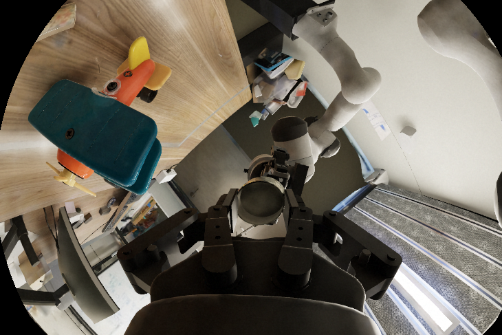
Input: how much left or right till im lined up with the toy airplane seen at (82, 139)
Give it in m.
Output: It's 0.227 m left.
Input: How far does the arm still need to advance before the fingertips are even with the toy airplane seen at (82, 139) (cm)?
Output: 1.7 cm along the approach axis.
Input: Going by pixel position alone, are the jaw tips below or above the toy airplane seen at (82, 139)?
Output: In the 2D image, the jaw tips are below the toy airplane seen at (82, 139).
